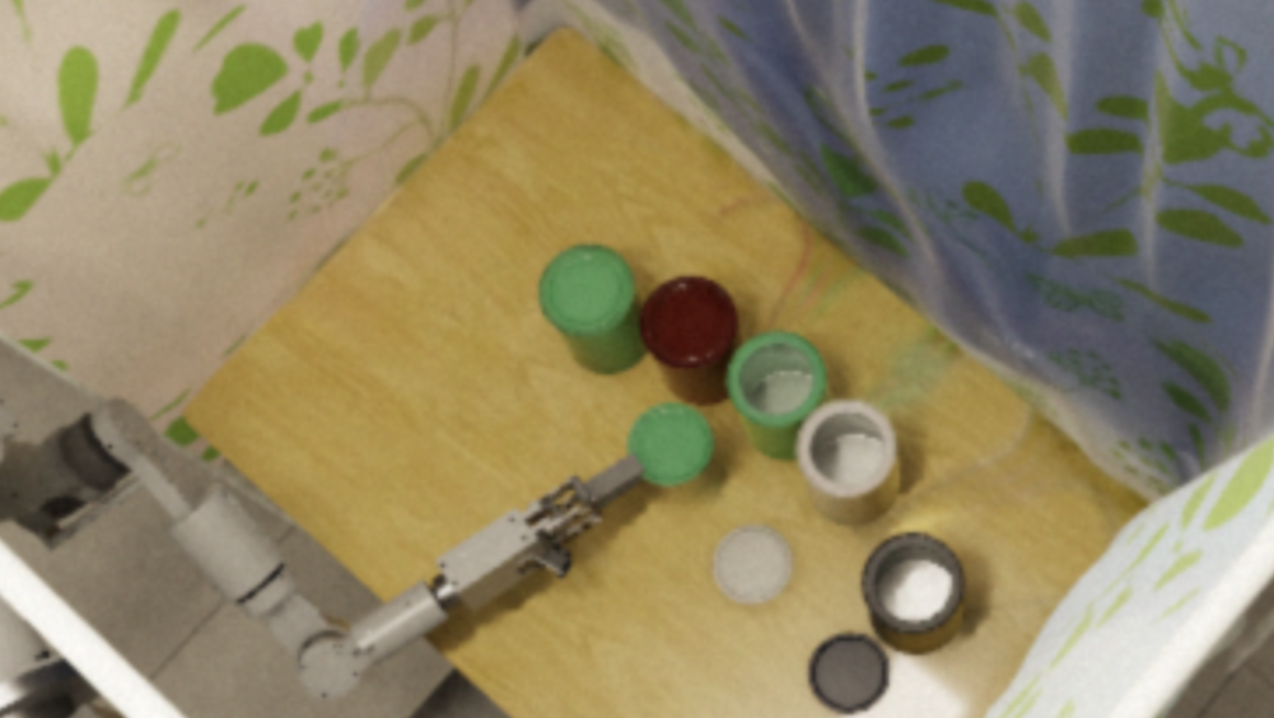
What's the grasp width for the green lid at (677, 439)? Give it in meters. Number only.
Answer: 0.09
The white jar at (852, 478): how wide? Give it in meters. Number only.
Answer: 0.10
How far into the scene is the green jar at (764, 404), counting from the camera? Give it in meters. Number only.
Answer: 2.11
the depth at the dark red lid at (701, 330)? Give it in meters. Number only.
Answer: 2.00
Jaw opening for the dark red lid at (701, 330)? Give it in meters. Number only.
Answer: 0.09
Do you know how wide the black jar at (915, 565) is? Give it in meters. Number only.
Answer: 0.10
How wide does the white lid at (761, 565) measure? Give it in meters. Number only.
Answer: 0.09
